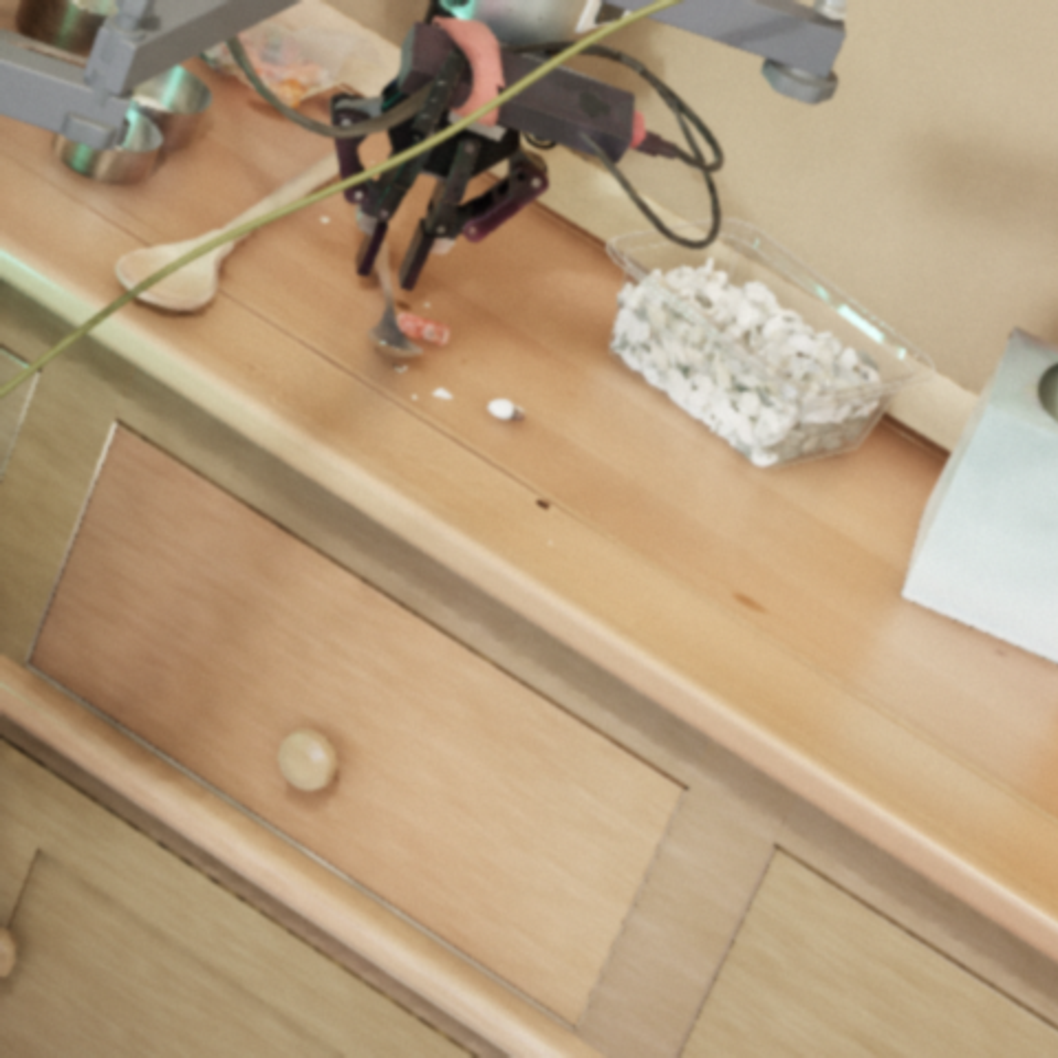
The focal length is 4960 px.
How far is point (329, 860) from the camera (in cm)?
286.5
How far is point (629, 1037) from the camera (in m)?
2.803
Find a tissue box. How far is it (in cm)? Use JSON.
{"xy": [1028, 439], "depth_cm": 276.3}
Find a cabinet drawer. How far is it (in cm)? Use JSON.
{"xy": [267, 613], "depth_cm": 283.6}
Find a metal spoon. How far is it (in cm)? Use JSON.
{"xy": [384, 333], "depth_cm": 284.7}
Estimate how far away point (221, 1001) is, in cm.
293.4
